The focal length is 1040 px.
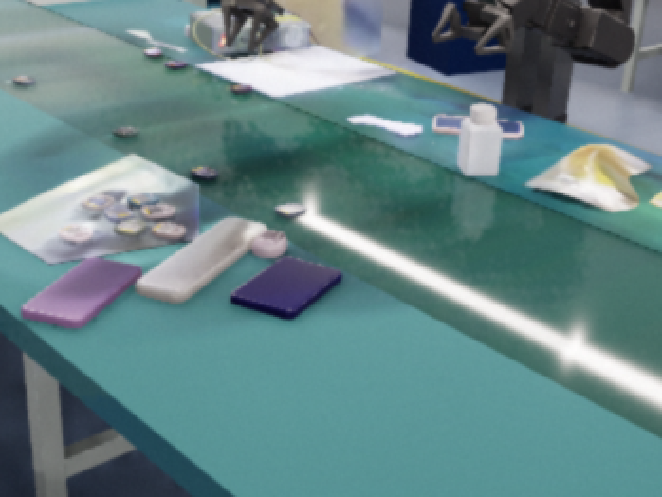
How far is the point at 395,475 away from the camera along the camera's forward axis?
92.3cm

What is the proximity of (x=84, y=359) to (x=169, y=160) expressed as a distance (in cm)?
63.4

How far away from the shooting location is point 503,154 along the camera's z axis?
175.6cm

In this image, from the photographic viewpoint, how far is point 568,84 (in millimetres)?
2426

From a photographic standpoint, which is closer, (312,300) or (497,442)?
(497,442)

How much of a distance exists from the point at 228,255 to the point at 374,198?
33.5 cm

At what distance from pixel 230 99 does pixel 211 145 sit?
26.3 cm

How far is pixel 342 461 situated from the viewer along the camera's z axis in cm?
93.8

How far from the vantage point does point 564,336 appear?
46.92 inches

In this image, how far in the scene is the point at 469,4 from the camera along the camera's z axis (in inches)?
75.74

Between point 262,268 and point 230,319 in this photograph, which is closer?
point 230,319

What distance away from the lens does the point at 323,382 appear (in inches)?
41.72

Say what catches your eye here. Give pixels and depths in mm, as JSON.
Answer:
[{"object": "white rectangular sheet", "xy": [319, 63], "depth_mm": 2227}]

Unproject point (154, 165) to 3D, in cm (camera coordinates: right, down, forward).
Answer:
(-26.7, -12.5, 159.6)

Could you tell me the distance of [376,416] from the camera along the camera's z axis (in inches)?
39.64

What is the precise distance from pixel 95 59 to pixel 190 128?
48.2 cm

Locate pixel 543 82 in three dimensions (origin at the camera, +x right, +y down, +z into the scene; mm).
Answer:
(491, -384, 2398)

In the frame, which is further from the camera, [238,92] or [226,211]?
[238,92]
